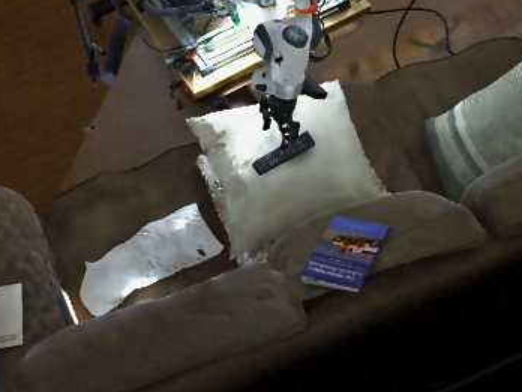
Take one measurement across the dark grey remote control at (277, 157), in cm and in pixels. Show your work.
Physical size ≈ 17.9 cm
Edge pixels: (255, 170), (311, 137)
Size in the image = sqrt((311 - 255)^2 + (170 - 137)^2) = 65 px
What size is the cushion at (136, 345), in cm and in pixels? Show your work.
Physical size ≈ 68.6 cm
Edge pixels: (13, 389), (289, 292)
Size in the image = sqrt((289 - 13)^2 + (389 - 292)^2) = 293 px
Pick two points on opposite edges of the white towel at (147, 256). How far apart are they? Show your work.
Physical size ≈ 40.4 cm
Edge pixels: (79, 293), (206, 226)
Size in the image = sqrt((206 - 79)^2 + (293 - 226)^2) = 144 px
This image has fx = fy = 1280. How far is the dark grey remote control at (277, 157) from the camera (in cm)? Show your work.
Distance from the camera = focal length * physical size / size in the image = 1280 * 17.9 / 65 = 352.5 cm
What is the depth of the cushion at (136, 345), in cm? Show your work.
Distance from the camera = focal length * physical size / size in the image = 1280 * 68.6 / 293 = 299.7 cm
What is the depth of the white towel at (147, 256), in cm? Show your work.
Distance from the camera = focal length * physical size / size in the image = 1280 * 40.4 / 144 = 359.1 cm
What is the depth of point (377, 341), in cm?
331.4
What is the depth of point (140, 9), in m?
3.92
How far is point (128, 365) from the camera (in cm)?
300.6
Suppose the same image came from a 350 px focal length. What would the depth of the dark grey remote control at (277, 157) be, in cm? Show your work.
Distance from the camera = focal length * physical size / size in the image = 350 * 17.9 / 65 = 96.4 cm
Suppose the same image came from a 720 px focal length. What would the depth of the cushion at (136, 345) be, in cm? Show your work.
Distance from the camera = focal length * physical size / size in the image = 720 * 68.6 / 293 = 168.6 cm
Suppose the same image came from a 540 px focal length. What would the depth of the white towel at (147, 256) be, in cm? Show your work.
Distance from the camera = focal length * physical size / size in the image = 540 * 40.4 / 144 = 151.5 cm
